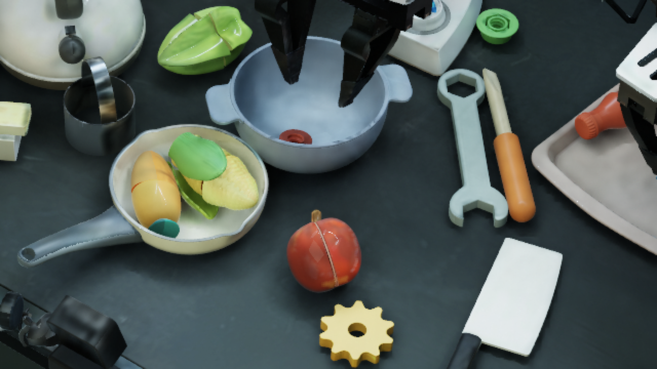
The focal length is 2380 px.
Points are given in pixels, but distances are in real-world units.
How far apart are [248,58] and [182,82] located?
80 mm

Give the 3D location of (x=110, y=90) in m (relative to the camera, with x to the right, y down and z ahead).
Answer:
(-0.163, -0.070, 1.781)

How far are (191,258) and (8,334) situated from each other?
0.146 m

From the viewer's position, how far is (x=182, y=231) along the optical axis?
1767mm

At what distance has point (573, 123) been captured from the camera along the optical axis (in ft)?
6.055

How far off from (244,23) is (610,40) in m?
0.297

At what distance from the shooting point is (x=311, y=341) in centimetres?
170.3

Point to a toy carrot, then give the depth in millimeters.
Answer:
(165, 214), 1741 millimeters

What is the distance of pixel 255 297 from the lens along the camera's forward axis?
5.673ft

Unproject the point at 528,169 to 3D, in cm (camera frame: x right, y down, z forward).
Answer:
(15.3, -1.1, 182.8)

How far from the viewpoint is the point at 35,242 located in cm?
170.6

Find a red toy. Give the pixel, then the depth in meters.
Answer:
[303,252], 1.702 meters

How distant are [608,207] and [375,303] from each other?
20.4 centimetres

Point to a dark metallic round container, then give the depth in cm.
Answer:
(95, 79), 177.7 cm

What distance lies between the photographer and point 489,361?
169.8 cm

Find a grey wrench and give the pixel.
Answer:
[477,170]

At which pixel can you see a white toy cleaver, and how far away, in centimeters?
[501, 322], 171.4 centimeters

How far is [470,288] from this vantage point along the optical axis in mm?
1744

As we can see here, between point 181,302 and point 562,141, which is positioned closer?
point 181,302

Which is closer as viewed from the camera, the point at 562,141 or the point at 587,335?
the point at 587,335

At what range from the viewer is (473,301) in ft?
5.692

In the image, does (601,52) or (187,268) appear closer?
(187,268)

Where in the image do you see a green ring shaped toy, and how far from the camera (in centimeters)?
(490, 21), 192.0 centimeters
